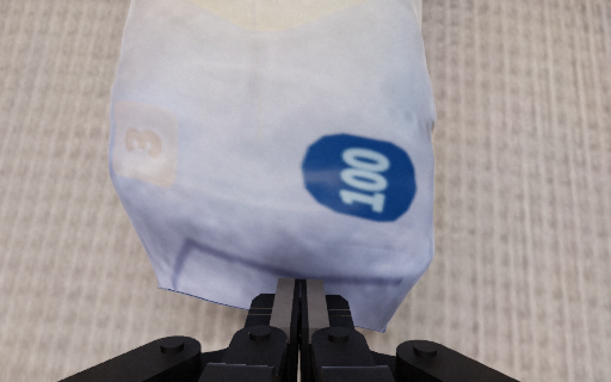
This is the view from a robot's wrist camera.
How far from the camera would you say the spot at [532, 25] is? 280 mm
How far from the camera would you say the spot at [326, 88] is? 139 mm
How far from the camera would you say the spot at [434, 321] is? 236 mm
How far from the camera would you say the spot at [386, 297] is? 158 mm
